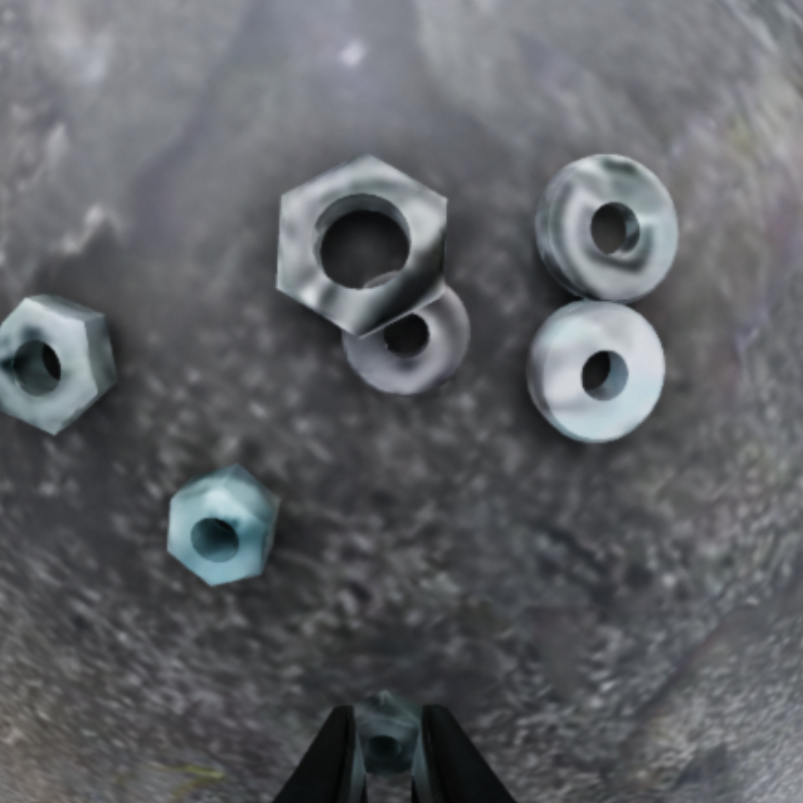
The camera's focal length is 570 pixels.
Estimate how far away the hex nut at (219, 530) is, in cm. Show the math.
True size ≈ 1.8 cm
Endpoints: (189, 567), (261, 483)
Size in pixels = √((261 - 189)² + (567 - 483)²) = 111 px
Depth = focal length · true size / size in pixels = 570 · 1.8 / 111 = 9.2 cm
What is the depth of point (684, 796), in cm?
13.5
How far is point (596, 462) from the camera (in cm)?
9.4
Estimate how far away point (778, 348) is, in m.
0.087
